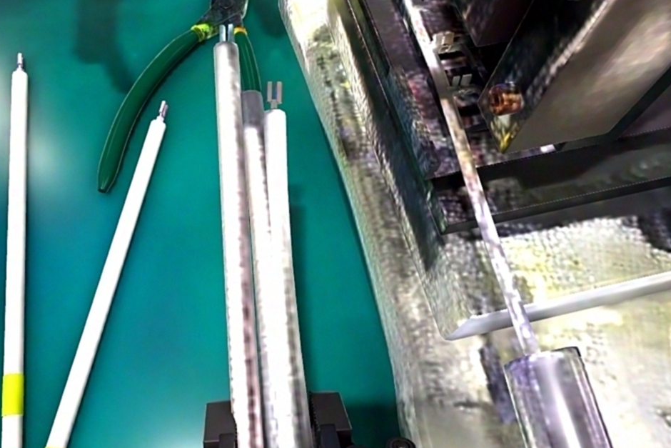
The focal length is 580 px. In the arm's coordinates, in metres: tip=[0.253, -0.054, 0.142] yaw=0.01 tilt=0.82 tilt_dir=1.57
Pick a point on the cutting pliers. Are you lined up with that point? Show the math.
Cutting pliers: pixel (146, 81)
Going straight down, the gripper lands at: (268, 435)
Gap right in the image ~ -0.046 m
Gap up in the image ~ 0.177 m
Image right, in the arm's axes = (cos(yaw), sin(yaw)) = (cos(0.01), sin(0.01)) = (1.000, 0.010)
Image up, in the arm's axes = (-sin(yaw), cos(yaw)) = (-0.010, 1.000)
Move = gap right * image right + gap up * image up = -0.046 * (1.000, 0.010) + 0.177 * (-0.010, 1.000) = (-0.048, 0.177) m
Target = tip + move = (0.253, -0.054) + (-0.048, 0.177) = (0.205, 0.123) m
Length of the move = sqrt((-0.048)**2 + 0.177**2) = 0.183 m
Lined up (within 0.02 m)? 0.183 >= 0.02, so no
